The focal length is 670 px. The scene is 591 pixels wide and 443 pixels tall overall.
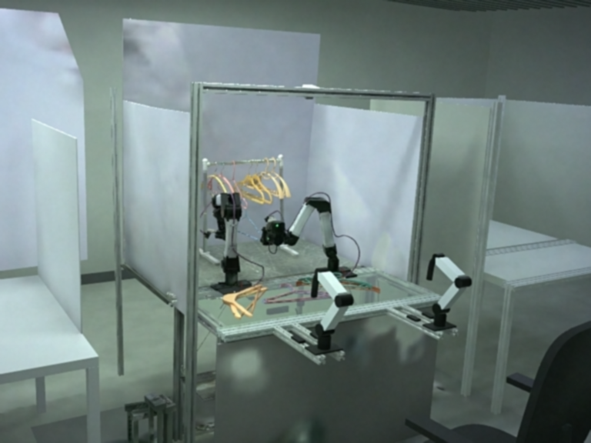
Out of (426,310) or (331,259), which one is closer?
(426,310)

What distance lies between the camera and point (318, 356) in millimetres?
2559

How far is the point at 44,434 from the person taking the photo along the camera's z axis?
11.020 ft

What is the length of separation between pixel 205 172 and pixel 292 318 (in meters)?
1.156

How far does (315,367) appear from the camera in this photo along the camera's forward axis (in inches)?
119.96

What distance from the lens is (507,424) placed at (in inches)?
144.22

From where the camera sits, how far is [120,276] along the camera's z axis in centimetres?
388.4

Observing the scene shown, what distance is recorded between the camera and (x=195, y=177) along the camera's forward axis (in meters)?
2.804

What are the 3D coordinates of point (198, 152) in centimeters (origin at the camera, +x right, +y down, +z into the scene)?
(-39.8, -28.4, 277.6)

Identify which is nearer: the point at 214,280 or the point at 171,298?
the point at 171,298

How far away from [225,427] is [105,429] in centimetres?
90.1

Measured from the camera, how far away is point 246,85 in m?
2.828

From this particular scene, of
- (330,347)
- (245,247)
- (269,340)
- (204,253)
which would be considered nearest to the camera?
(330,347)

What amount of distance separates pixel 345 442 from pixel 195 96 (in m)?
1.776

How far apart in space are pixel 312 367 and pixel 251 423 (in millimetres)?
364

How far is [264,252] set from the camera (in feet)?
13.143

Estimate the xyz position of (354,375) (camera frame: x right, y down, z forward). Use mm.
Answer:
(279, 730, 3185)

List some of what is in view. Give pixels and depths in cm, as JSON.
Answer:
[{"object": "wooden hangers", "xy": [229, 300], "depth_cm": 305.9}, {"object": "clothes rack", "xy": [213, 164], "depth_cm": 375.8}]
